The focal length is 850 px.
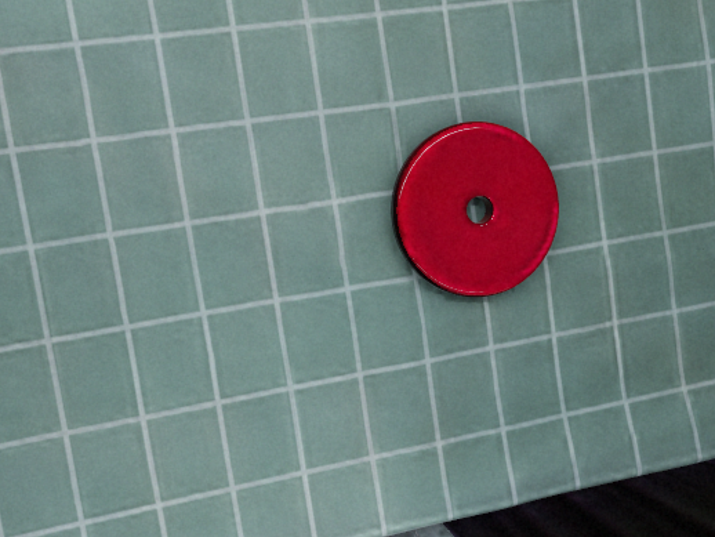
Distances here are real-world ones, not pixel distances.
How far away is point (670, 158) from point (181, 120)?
0.926ft

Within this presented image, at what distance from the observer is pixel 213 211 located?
17.37 inches

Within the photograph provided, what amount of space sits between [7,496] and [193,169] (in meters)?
0.190

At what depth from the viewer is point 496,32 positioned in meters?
0.470

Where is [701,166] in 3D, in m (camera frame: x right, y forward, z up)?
(0.205, 0.503, 0.061)

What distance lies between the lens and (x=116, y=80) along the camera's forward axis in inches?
16.78

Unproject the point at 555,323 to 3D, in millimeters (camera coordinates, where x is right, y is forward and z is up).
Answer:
(115, 489, -32)

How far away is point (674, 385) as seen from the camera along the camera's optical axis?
0.508 metres

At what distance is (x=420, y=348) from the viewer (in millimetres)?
471

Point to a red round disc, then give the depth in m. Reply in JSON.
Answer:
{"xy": [521, 178], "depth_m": 0.466}

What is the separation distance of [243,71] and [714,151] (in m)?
0.281

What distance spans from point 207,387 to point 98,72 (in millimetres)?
170

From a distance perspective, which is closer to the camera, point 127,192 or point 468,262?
point 127,192

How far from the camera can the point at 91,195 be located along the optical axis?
42.8 centimetres

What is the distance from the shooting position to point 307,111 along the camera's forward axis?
449 mm

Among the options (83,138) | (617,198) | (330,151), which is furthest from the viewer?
(617,198)

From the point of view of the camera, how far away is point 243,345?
1.475ft

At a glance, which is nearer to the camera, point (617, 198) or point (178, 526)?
point (178, 526)
